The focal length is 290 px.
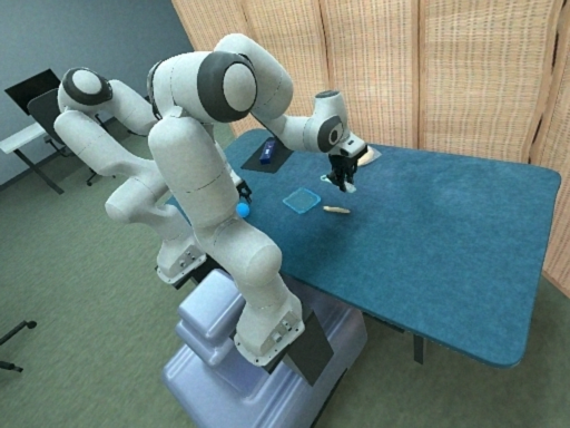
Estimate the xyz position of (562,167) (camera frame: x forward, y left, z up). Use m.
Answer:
(1.078, -1.016, 0.169)

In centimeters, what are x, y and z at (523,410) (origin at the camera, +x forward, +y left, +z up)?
(111.7, -90.6, -74.5)

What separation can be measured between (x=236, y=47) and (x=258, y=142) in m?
1.24

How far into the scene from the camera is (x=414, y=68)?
1184mm

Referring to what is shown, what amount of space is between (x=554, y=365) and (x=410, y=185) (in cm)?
94.2

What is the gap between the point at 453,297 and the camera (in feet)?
2.56

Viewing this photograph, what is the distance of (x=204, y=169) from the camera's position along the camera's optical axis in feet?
1.61

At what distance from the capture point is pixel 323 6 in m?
1.21

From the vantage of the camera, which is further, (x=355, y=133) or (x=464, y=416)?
(x=355, y=133)

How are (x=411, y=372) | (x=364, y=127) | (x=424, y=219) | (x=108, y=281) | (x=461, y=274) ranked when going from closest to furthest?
(x=461, y=274) → (x=424, y=219) → (x=411, y=372) → (x=364, y=127) → (x=108, y=281)

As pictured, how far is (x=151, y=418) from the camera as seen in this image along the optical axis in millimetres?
1511

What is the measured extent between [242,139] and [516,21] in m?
1.34

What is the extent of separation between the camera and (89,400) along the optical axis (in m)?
1.69

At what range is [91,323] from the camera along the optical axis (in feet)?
6.91

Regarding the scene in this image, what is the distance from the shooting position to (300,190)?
129.0 cm

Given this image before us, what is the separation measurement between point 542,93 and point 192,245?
4.416 feet

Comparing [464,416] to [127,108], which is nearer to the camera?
[127,108]
